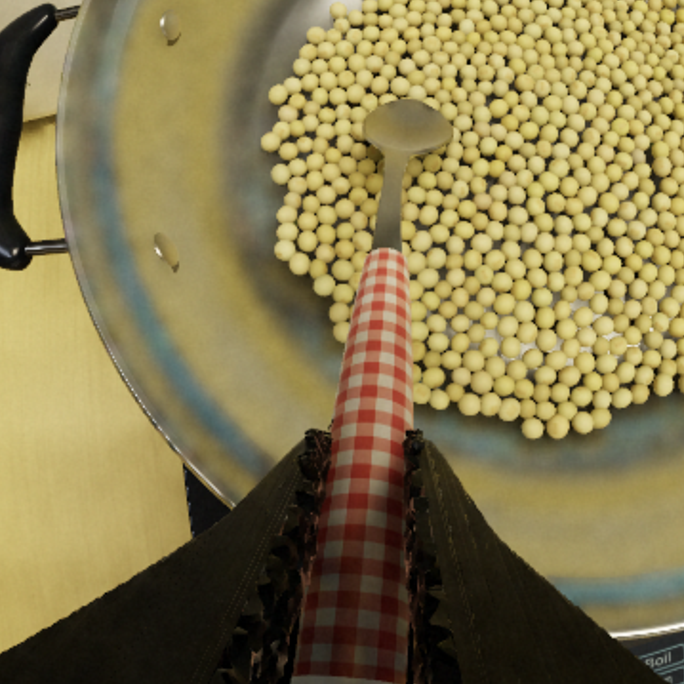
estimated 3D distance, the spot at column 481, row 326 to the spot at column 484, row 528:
5 inches
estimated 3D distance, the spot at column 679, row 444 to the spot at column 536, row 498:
2 inches
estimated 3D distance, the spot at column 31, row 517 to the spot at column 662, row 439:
10 inches
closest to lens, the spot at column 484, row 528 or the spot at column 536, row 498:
the spot at column 484, row 528
